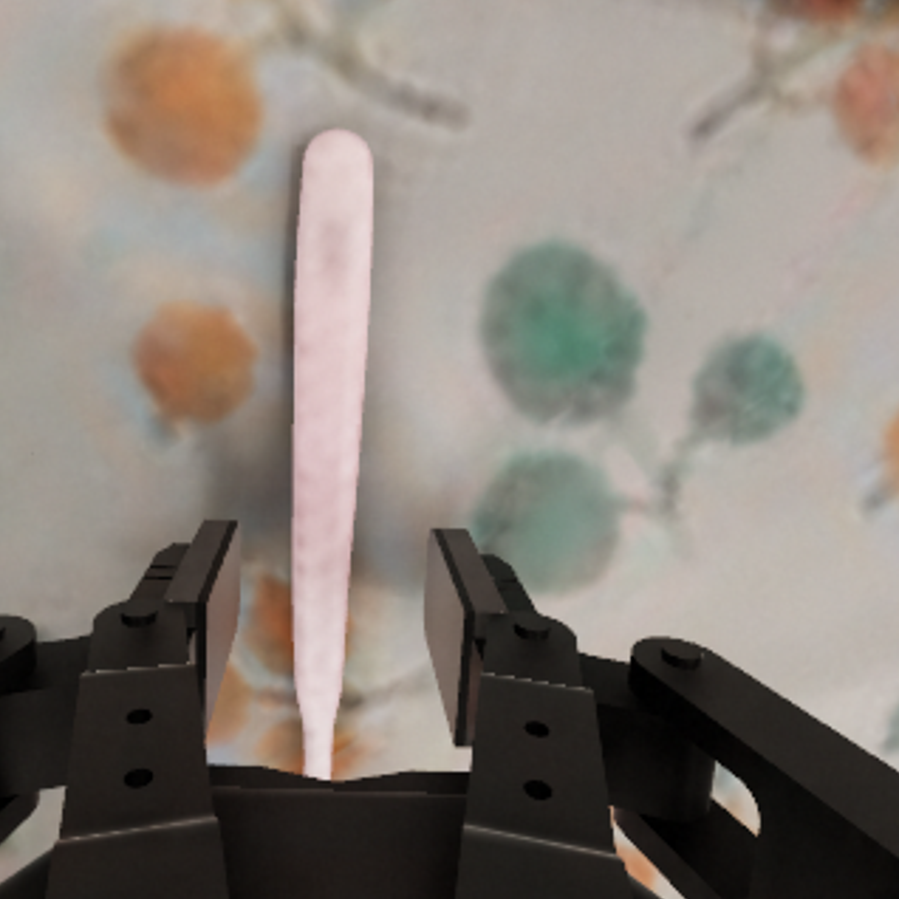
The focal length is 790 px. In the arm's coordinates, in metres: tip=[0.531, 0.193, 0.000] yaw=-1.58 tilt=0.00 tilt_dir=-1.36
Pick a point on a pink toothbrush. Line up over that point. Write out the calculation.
Pink toothbrush: at (326, 532)
Going straight down, the gripper lands at: (333, 570)
Error right in the image ≈ -0.002 m
Error up in the image ≈ 0.008 m
Image right, in the arm's axes = (cos(yaw), sin(yaw)) = (cos(-1.58), sin(-1.58)) = (-0.009, -1.000)
Image up, in the arm's axes = (-sin(yaw), cos(yaw)) = (1.000, -0.009)
Move = error right · image right + error up · image up = -0.002 · (-0.009, -1.000) + 0.008 · (1.000, -0.009) = (0.008, 0.002) m
Target = tip + move = (0.531, 0.193) + (0.008, 0.002) = (0.539, 0.195) m
Length of the move = √(0.008² + 0.002²) = 0.008 m
Lined up before moving (within 0.02 m)? 0.008 < 0.02, so yes
